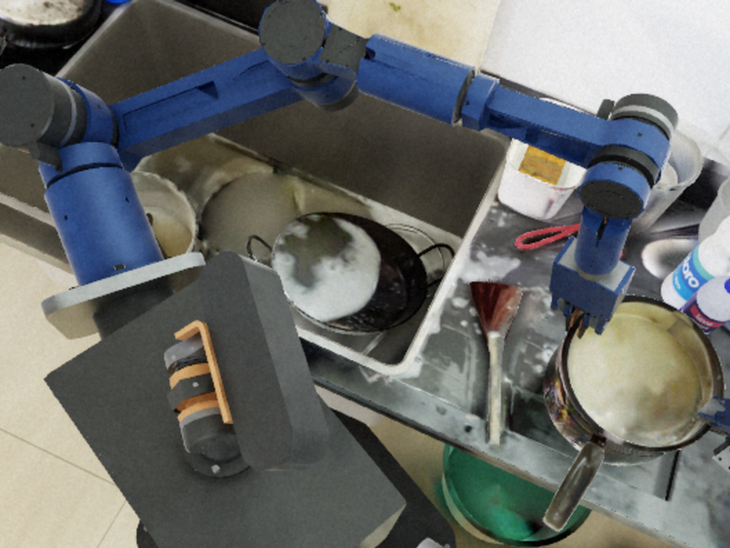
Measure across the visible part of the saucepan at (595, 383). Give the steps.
Actual size: about 20.4 cm
Endpoints: (565, 338), (647, 462)
Size in the image = sqrt((647 - 565)^2 + (462 - 338)^2) = 149 px
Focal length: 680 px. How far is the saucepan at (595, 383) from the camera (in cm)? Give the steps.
Distance = focal length * actual size / size in the image = 680 * 20.4 / 149 = 93.1 cm
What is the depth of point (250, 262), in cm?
47.1
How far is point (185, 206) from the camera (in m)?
1.434
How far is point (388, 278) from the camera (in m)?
1.491
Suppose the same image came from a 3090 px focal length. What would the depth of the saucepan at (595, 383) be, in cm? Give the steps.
Distance = focal length * actual size / size in the image = 3090 * 20.4 / 149 = 423.1 cm
